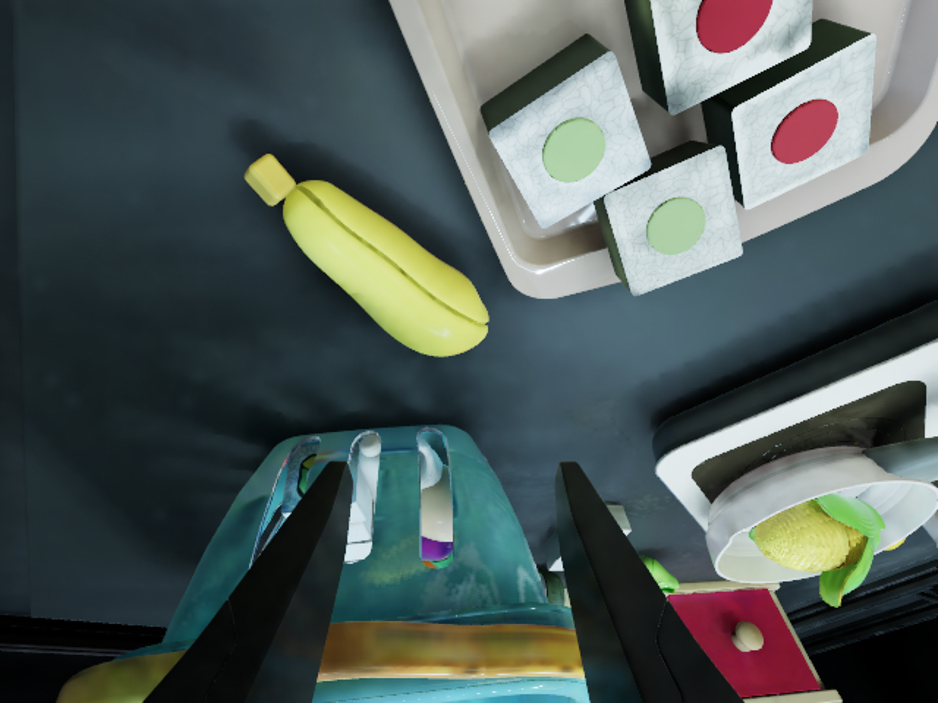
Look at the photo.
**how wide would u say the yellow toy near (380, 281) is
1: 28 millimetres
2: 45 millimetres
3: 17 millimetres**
1

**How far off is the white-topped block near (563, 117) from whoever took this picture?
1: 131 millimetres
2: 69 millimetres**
1

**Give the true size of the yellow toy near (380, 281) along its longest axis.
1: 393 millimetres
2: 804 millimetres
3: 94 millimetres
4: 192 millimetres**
3

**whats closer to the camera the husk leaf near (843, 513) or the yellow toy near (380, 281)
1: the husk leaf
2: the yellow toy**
2

